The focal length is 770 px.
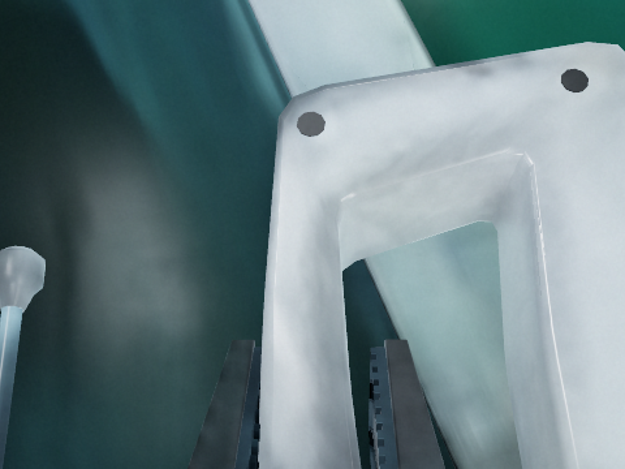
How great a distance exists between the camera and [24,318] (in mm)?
238

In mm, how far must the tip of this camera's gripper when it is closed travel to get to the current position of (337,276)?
29

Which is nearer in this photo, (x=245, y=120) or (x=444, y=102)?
(x=444, y=102)

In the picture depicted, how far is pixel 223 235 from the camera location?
24.7 cm

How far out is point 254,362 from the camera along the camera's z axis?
15.6 cm

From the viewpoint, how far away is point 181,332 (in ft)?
0.772

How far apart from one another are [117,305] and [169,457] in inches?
1.94

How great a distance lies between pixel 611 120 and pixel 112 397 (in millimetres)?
156

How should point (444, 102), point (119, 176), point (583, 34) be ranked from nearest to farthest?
1. point (444, 102)
2. point (119, 176)
3. point (583, 34)

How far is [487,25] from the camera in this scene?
27.8 cm

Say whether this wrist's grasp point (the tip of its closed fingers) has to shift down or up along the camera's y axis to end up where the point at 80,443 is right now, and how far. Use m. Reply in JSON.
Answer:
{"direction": "down", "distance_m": 0.026}

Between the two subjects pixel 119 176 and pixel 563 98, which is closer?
pixel 563 98

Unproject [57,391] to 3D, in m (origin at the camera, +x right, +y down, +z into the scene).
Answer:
(-0.075, 0.046, 0.229)

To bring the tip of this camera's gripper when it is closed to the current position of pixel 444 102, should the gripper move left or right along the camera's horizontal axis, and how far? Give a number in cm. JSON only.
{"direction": "right", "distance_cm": 2.7}

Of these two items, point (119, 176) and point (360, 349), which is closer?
point (360, 349)

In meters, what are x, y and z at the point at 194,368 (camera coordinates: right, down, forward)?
(-0.035, 0.040, 0.231)

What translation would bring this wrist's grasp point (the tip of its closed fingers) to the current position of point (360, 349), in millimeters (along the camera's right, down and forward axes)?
(13, 1, 68)

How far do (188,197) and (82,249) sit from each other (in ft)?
0.121

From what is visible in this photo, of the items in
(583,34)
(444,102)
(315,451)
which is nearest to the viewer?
(315,451)

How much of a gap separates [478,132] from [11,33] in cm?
18.9

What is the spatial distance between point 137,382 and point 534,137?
13.6 cm

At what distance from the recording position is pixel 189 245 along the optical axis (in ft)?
0.806

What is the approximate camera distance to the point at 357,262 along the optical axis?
0.796 ft

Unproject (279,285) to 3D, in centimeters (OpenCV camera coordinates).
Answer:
(-0.6, 1.0, 15.0)

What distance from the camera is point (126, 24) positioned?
27.8cm

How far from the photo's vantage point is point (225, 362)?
0.154 metres

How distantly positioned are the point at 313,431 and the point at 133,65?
0.174 metres
